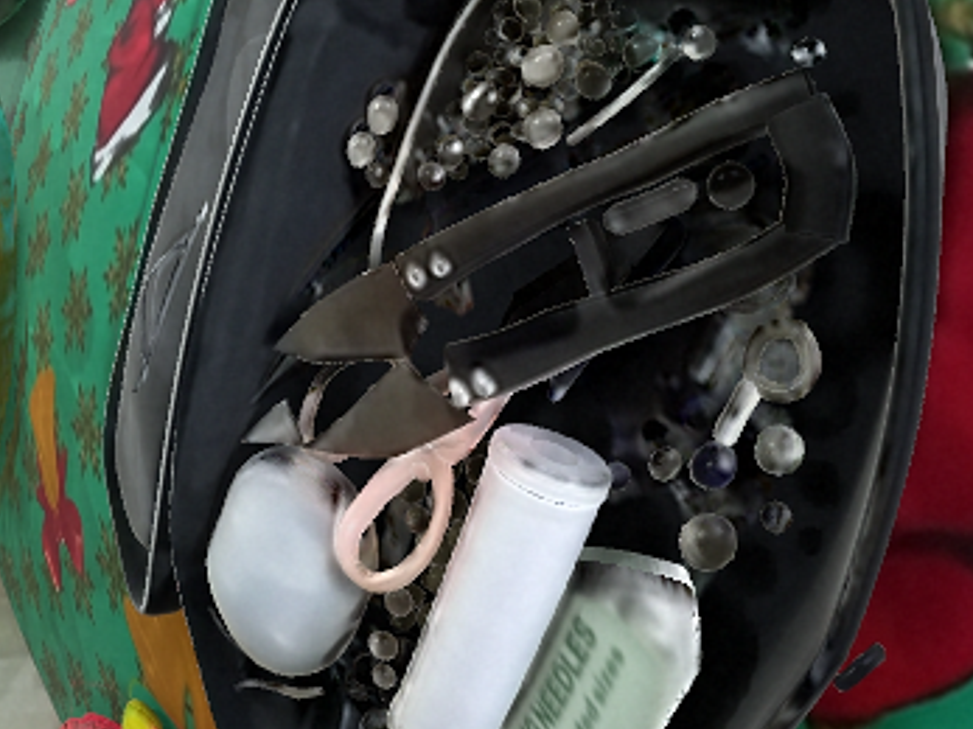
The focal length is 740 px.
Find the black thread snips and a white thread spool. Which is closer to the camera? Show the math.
Black thread snips: pixel (329, 329), depth: about 12.3 cm
White thread spool: pixel (553, 494), depth: about 9.9 cm
Depths: 9.9 < 12.3
Closer: white thread spool
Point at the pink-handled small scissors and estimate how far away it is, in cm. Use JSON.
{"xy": [447, 452], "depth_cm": 11.2}
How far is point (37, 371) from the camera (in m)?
0.320
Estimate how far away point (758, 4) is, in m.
0.108
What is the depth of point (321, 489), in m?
0.128
